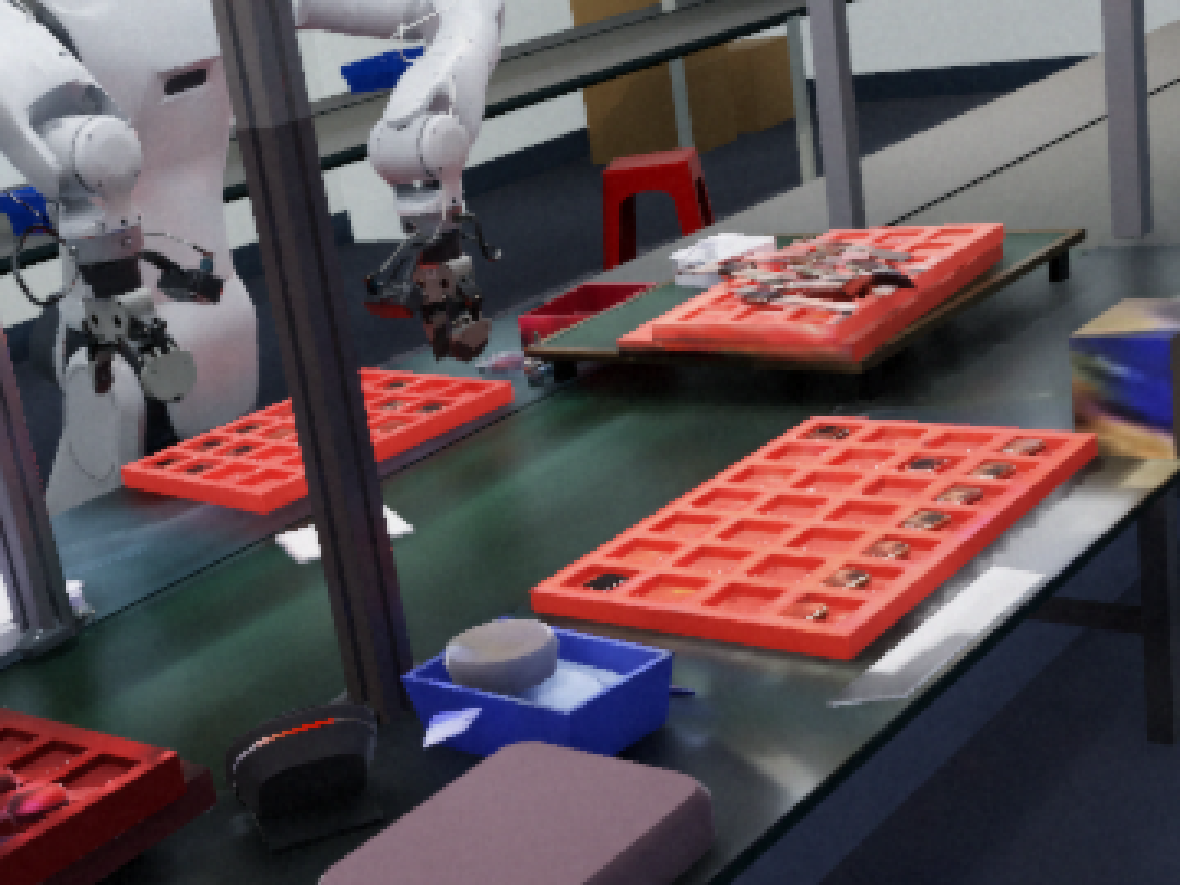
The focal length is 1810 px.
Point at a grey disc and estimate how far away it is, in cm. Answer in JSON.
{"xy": [532, 657], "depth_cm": 128.9}
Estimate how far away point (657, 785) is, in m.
1.133
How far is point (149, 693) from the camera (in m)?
1.535
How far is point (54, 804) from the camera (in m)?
1.103
